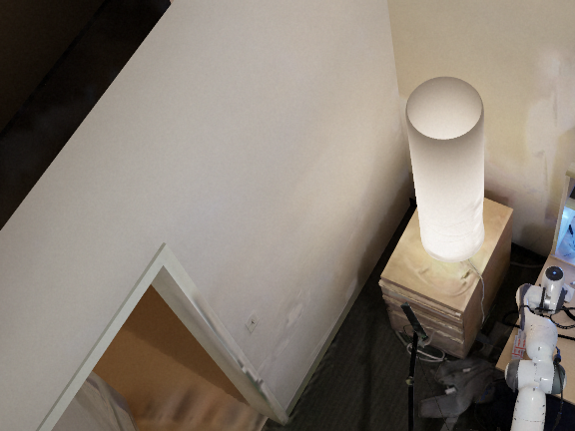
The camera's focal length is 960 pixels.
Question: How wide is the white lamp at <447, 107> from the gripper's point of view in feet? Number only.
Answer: 0.9

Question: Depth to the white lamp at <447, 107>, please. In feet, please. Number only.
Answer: 11.3

